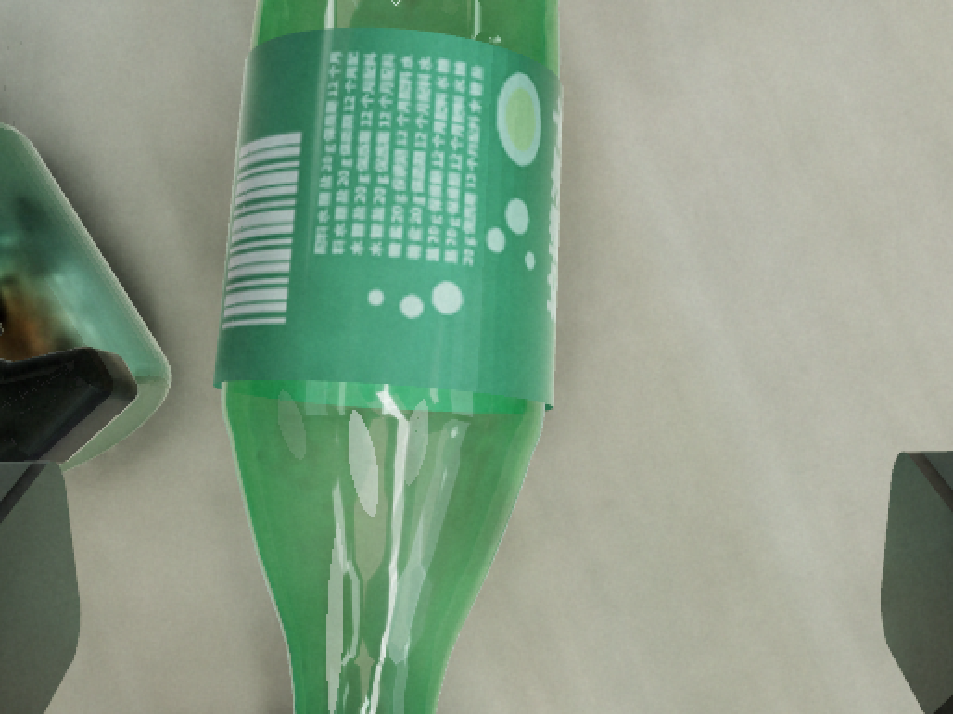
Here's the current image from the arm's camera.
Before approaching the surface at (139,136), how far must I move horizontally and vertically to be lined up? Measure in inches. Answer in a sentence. You'd go 2.9 in left and 0.6 in up.
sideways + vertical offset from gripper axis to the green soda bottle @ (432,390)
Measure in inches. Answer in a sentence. Move 0.3 in left and 0.5 in down.
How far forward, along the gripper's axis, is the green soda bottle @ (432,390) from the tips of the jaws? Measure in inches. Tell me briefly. Approx. 3.2 in.
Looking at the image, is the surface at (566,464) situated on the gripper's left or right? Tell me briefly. Confirmed: right.
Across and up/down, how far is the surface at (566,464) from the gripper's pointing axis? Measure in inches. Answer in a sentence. Go 0.6 in right and 1.7 in down.
